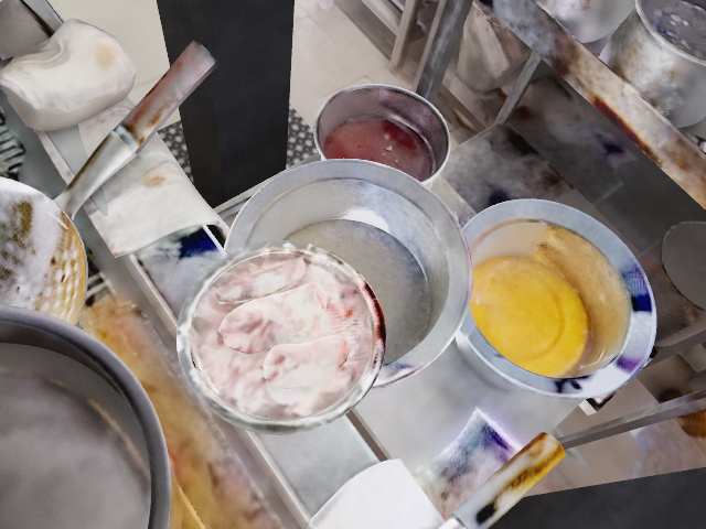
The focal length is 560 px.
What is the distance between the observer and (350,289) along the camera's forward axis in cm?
49.3

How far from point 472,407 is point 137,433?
0.541 meters

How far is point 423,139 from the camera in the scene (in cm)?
89.0

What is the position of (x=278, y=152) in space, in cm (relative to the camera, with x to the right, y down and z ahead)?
(-14.1, -21.2, 106.2)

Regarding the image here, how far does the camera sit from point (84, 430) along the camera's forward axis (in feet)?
1.114

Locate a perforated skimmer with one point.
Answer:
[38,267]

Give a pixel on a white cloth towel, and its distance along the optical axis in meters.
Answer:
[54,83], 0.528 meters

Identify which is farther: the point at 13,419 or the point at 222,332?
the point at 222,332

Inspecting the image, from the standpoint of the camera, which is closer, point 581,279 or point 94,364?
point 94,364

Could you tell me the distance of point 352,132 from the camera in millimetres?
879

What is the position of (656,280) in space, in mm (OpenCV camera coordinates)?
(557, 29, 1030)

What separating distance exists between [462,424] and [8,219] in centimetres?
59.7

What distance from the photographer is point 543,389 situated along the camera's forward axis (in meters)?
0.648

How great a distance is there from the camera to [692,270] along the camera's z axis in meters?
1.167

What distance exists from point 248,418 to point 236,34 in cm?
54.8

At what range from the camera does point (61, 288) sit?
0.529m

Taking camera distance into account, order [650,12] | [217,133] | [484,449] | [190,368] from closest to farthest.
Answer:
[190,368] < [650,12] < [484,449] < [217,133]

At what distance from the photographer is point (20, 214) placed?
544mm

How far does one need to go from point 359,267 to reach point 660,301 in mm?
628
